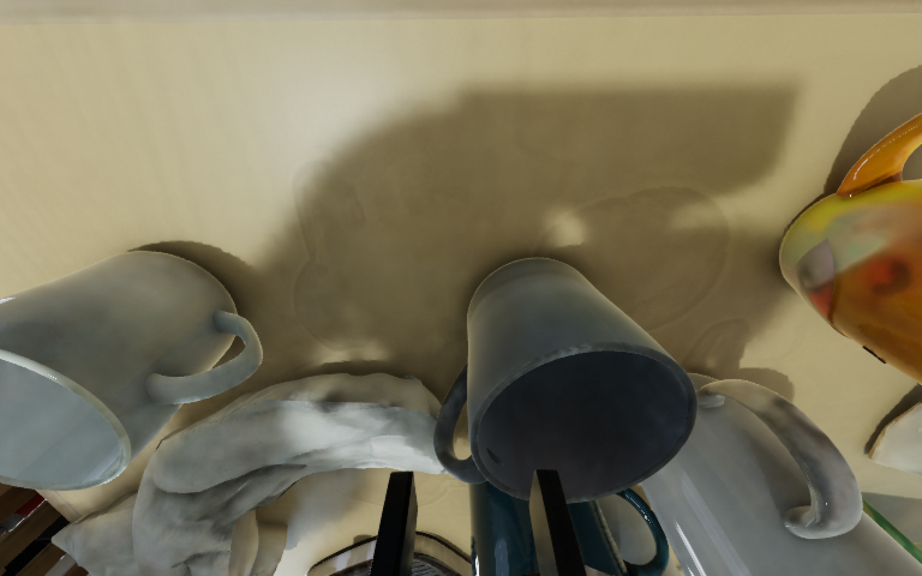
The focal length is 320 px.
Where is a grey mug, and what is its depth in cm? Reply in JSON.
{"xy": [533, 365], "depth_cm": 10.6}
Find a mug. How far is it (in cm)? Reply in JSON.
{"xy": [75, 341], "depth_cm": 11.5}
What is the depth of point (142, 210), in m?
0.163
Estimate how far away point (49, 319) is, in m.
0.115
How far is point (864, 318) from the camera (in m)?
0.139
